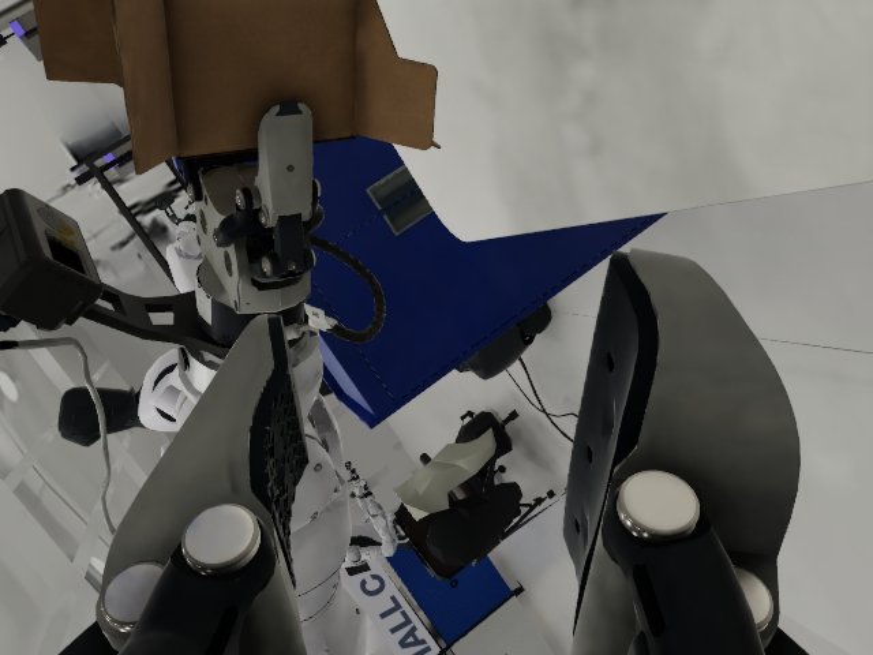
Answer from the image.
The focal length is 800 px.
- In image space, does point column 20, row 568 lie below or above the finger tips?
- below
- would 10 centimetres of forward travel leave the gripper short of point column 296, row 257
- yes
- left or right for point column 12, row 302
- left
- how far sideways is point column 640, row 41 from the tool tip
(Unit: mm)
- 90 millimetres to the right
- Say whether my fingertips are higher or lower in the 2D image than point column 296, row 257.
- lower
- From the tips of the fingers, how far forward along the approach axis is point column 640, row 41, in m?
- approx. 0.275 metres
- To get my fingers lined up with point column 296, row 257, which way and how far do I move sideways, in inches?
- 2.7 inches to the left
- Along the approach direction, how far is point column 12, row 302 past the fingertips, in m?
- approx. 0.158 metres
